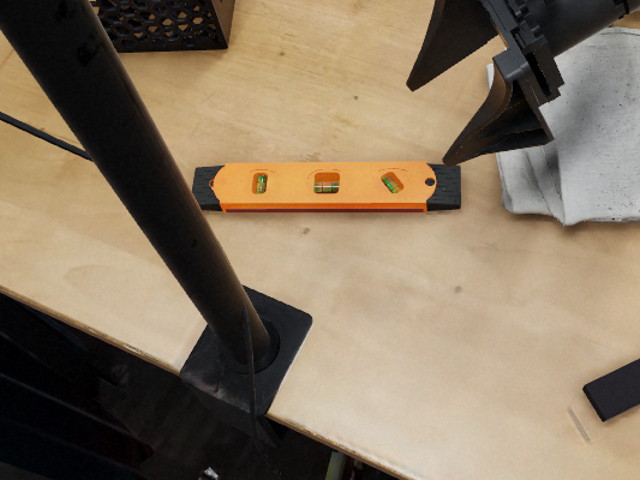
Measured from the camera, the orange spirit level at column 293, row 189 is 66 centimetres away.
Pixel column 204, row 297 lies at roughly 49 centimetres from the camera.
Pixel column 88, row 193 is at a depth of 71 centimetres.
